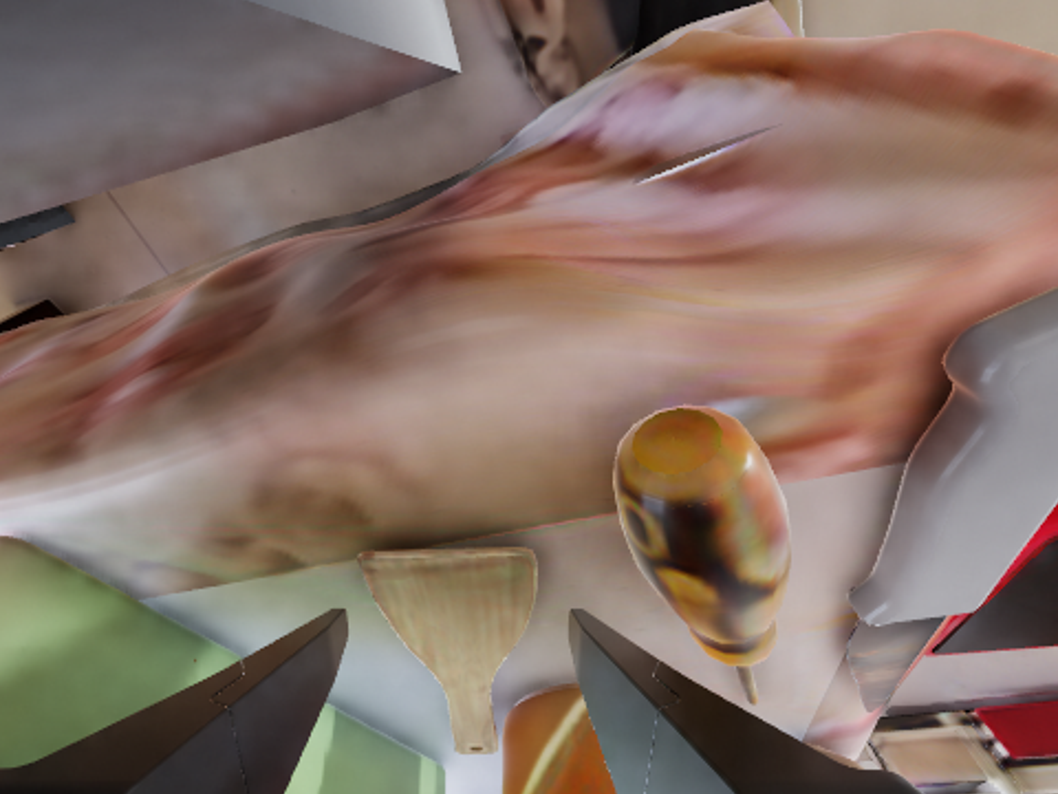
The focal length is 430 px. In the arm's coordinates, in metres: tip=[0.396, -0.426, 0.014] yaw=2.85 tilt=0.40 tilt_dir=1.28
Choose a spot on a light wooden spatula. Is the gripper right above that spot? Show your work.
Light wooden spatula: pixel (479, 589)
Spot straight below the gripper: (459, 592)
Gap right in the image ≈ 0.007 m
Gap up in the image ≈ 0.002 m
Image right, in the arm's axes = (cos(yaw), sin(yaw)) = (cos(2.85), sin(2.85)) = (-0.958, 0.287)
Image up, in the arm's axes = (-sin(yaw), cos(yaw)) = (-0.287, -0.958)
Move = gap right × image right + gap up × image up = 0.007 × (-0.958, 0.287) + 0.002 × (-0.287, -0.958) = (-0.007, 0.000) m
New position = tip + move = (0.396, -0.426) + (-0.007, 0.000) = (0.389, -0.426) m
Distance to move = √((-0.007)² + 0.000²) = 0.007 m
Lined up (within 0.02 m)? 0.007 < 0.02, so yes
